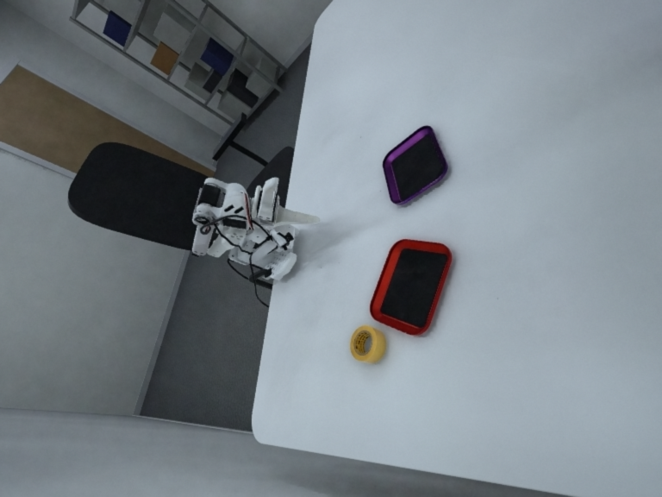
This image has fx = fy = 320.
Compare the depth of pixel column 58, row 449 and the red dish at column 405, row 303; which is closer to the camera? It's the red dish at column 405, row 303.
Estimate how far from the lens the yellow tape at column 380, row 345 is. Its depth is about 0.373m.
Judging by depth only, is pixel column 340, row 483 nearer to the viewer than pixel column 583, row 489? True or false? false
Work out which of pixel column 599, row 446 and the purple dish at column 409, row 176 is closer to the camera. It looks like pixel column 599, row 446 is nearer.
